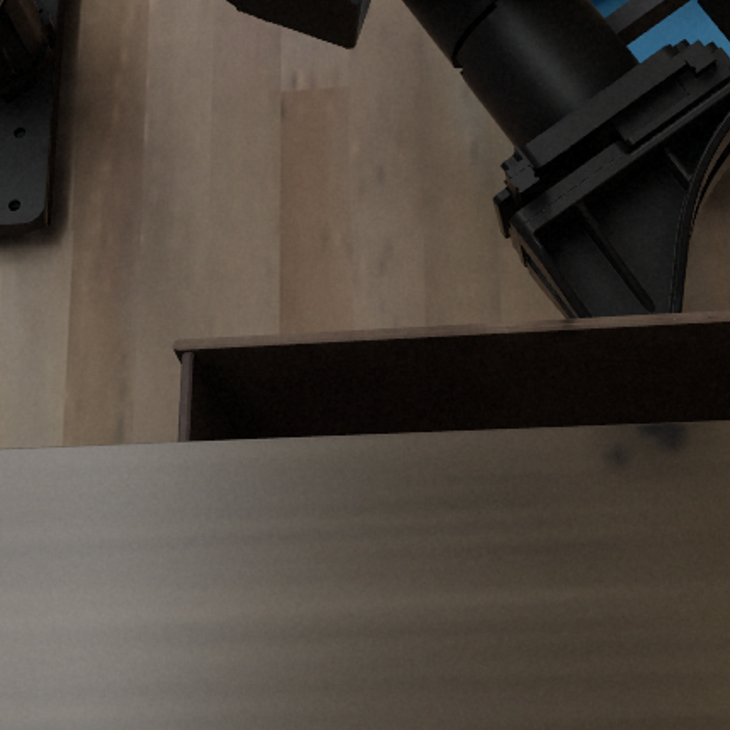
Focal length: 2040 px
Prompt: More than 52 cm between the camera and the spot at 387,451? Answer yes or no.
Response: No

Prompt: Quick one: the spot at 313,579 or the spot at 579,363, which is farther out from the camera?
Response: The spot at 579,363

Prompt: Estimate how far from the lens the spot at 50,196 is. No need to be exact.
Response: 99 cm

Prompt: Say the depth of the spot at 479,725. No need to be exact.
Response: 38 cm

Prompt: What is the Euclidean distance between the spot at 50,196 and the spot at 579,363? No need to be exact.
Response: 39 cm

